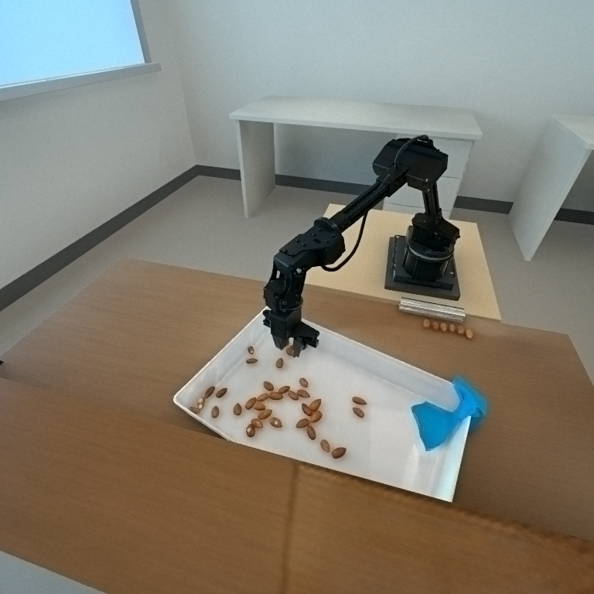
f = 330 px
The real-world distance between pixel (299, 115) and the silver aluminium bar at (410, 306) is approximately 1843 mm.
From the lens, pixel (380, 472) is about 434 mm away.
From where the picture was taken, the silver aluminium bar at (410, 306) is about 663 mm away.
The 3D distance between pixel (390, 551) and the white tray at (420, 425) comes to 234 mm.
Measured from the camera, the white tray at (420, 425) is 485 mm away.
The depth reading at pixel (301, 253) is 430 mm.
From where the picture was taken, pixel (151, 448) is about 340 mm away.
